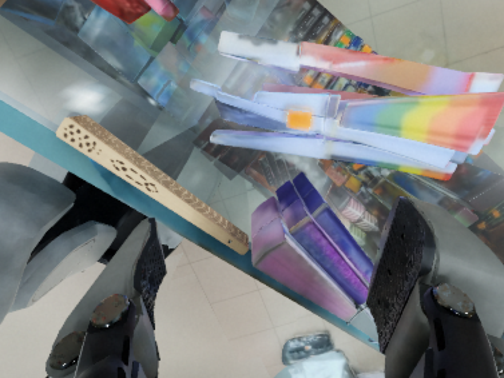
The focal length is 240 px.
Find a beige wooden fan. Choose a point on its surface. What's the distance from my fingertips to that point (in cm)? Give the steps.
Where the fingertips would meet: pixel (270, 215), depth ≈ 11.5 cm
Beige wooden fan: pixel (151, 179), depth ≈ 21.7 cm
Ahead = object depth - fingertip depth = 21.7 - 11.5 = 10.2 cm
Right of the fingertips ≈ -10.6 cm
Down from the fingertips ≈ -0.6 cm
Straight-line distance = √(ahead² + right² + down²) = √(10.2² + (-10.6)² + (-0.6)²) = 14.7 cm
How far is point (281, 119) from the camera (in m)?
0.184
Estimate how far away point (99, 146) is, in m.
0.207
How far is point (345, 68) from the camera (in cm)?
19.8
